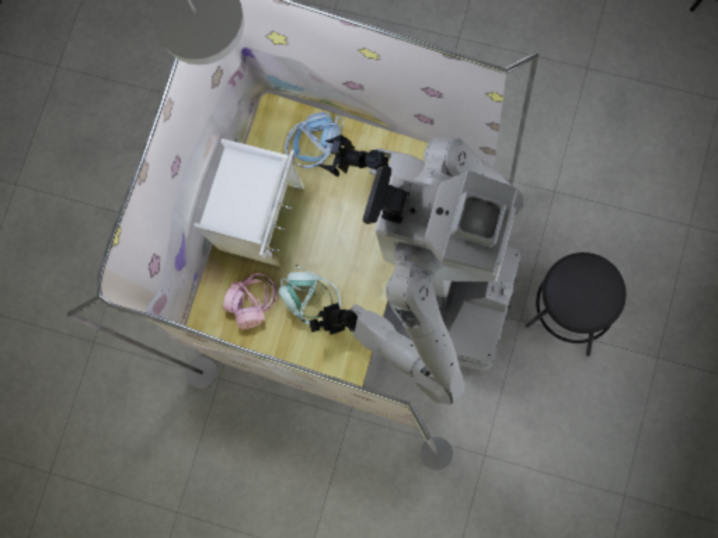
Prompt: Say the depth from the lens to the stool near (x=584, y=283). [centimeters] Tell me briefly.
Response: 413 cm, roughly.

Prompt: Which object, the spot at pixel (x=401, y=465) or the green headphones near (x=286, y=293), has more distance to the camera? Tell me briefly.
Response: The spot at pixel (x=401, y=465) lies farther out.

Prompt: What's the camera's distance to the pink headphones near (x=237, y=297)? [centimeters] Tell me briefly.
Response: Depth: 387 cm.

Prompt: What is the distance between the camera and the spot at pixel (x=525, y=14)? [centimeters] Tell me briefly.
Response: The depth is 487 cm.

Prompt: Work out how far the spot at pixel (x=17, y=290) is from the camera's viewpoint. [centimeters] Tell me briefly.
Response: I'd estimate 482 cm.

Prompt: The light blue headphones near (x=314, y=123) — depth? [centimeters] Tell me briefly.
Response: About 397 cm.

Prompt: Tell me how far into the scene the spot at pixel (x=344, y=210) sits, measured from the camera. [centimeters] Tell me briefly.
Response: Around 399 cm.

